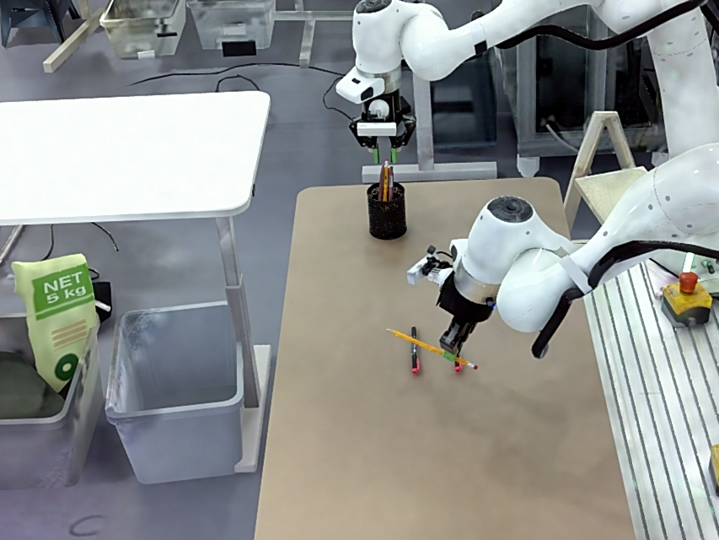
<question>Which is farther away in this picture, pixel <67, 506> or the emergency stop button at <689, 306>?
[A] pixel <67, 506>
[B] the emergency stop button at <689, 306></question>
<answer>[A] pixel <67, 506></answer>
<question>Need depth of the black mesh pen holder at <376, 215> from the camera.
[A] 1 ft
[B] 4 ft
[C] 8 ft
[D] 2 ft</question>
<answer>[C] 8 ft</answer>
<question>How distant is the emergency stop button at <689, 306> from the black mesh pen holder at <376, 215>?
[A] 3 ft
[B] 1 ft
[C] 2 ft
[D] 5 ft</question>
<answer>[C] 2 ft</answer>
<question>What is the direct line distance between pixel <172, 385> and pixel <469, 281>?
[A] 9 ft
[B] 4 ft
[C] 6 ft
[D] 15 ft</question>
<answer>[C] 6 ft</answer>
